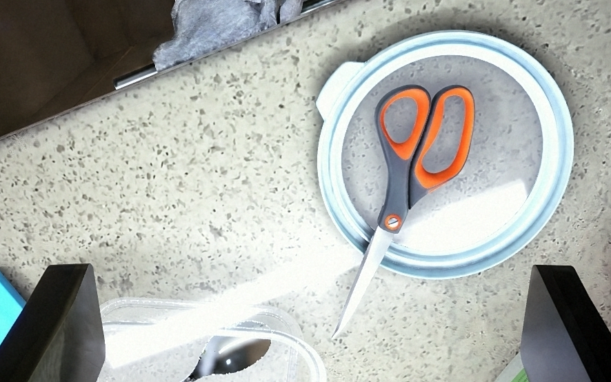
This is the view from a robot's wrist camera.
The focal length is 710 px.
Input: how far away is the surface at (134,47) from the surface at (305,237)
Output: 733 mm.
Input: Does the surface at (45,76) lie farther from the camera than the spoon at pixel (221,348)? Reply YES or NO.
Output: YES.
Input: Please report the distance between the lens and the surface at (429,95).
Output: 498 mm.
